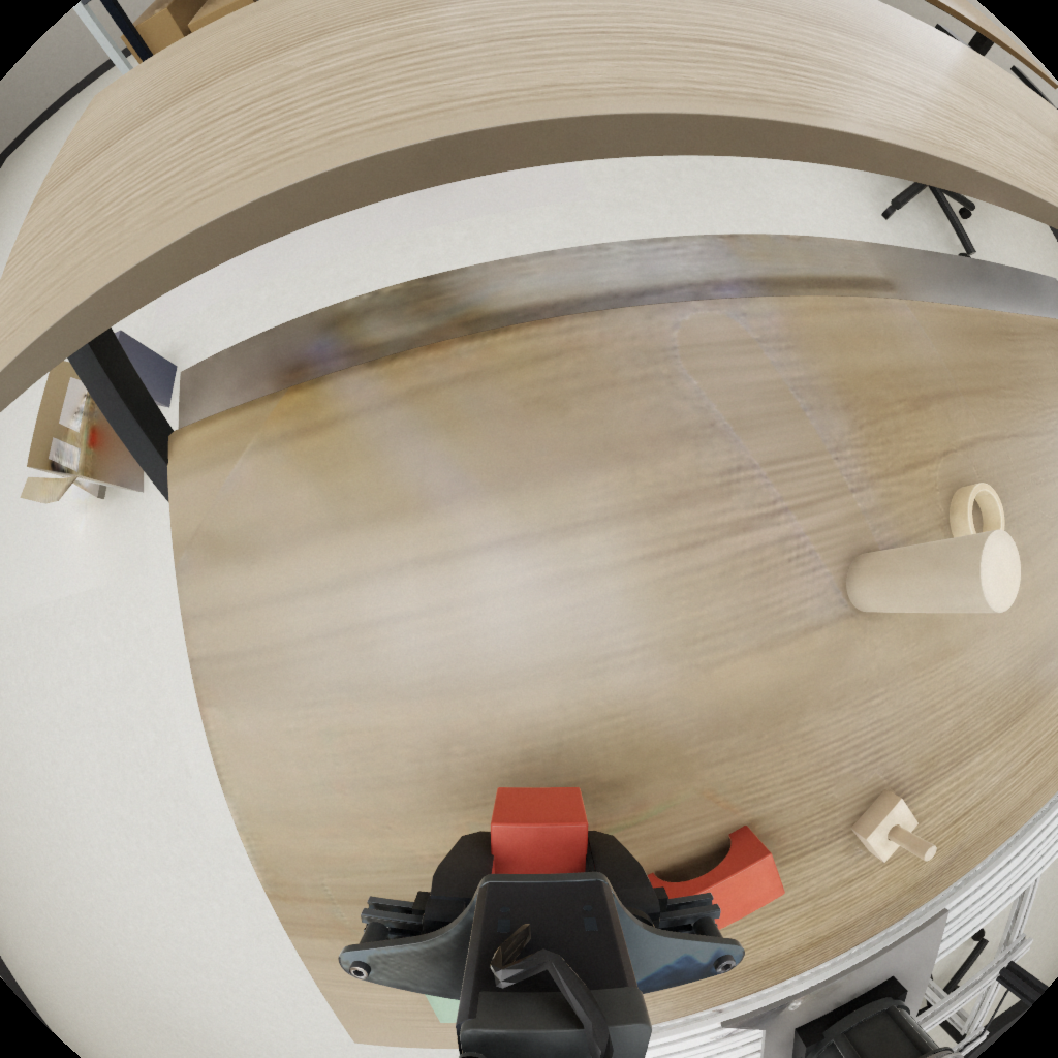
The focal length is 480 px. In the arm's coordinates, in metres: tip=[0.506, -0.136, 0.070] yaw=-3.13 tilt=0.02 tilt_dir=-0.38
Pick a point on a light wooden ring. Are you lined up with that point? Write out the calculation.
Light wooden ring: at (995, 519)
Where the gripper would land: (538, 801)
Offset right in the picture: about 0.276 m
Offset up in the picture: about 0.129 m
Picture right, in the arm's axes = (cos(yaw), sin(yaw)) = (cos(-3.13), sin(-3.13)) = (-1.000, -0.012)
Picture up, in the arm's axes = (-sin(yaw), cos(yaw)) = (0.012, -1.000)
Move = offset right * picture right + offset up * picture up = 0.276 * (-1.000, -0.012) + 0.129 * (0.012, -1.000) = (-0.274, -0.132) m
Target = tip + move = (0.506, -0.136) + (-0.274, -0.132) = (0.232, -0.268) m
Distance to move = sqrt((-0.274)^2 + (-0.132)^2) = 0.304 m
Lined up (within 0.02 m)? 0.304 >= 0.02, so no
